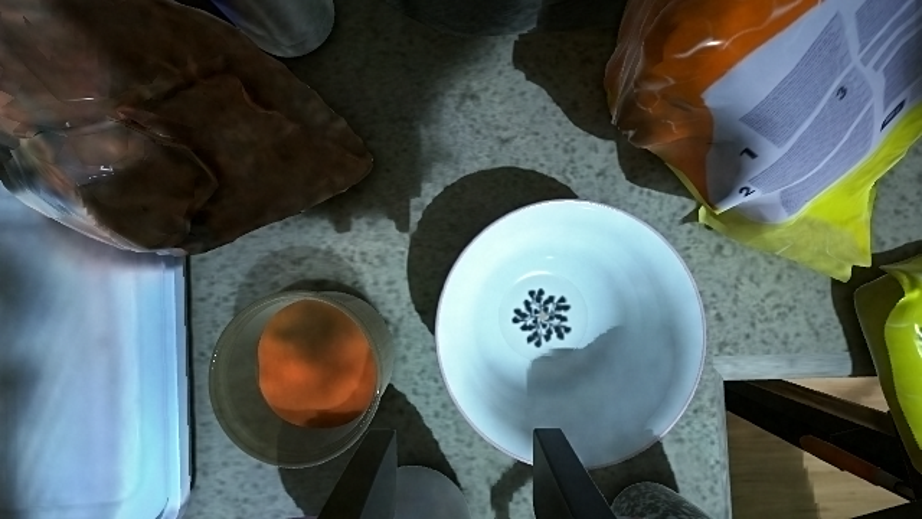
teleop check: sideways distance from claw to the white bowl seen at 551,317? Reply in plain English.
Best guess: 6.5 cm to the right.
After going 30 cm forward, am I still short of the white bowl seen at 551,317?
no
How far is pixel 512,401 from the end effector fingertips? Reply in plain English.
approx 12.3 cm
Lining up with pixel 435,283 — what's the left/right and up/down move for the gripper? Reply in plain English.
About 2.0 cm to the left and 4.3 cm up.
Distance of pixel 139,463 from the gripper fingertips? Reply in plain English.
I estimate 27.5 cm.
Report the depth value at pixel 435,283. Reply in plain English.
Estimated at 23.3 cm.
In the eye-in-hand camera, how far vertically is the white bowl seen at 551,317 from the gripper's approach line? Reply in plain English.
Shift 1.8 cm up to line up.
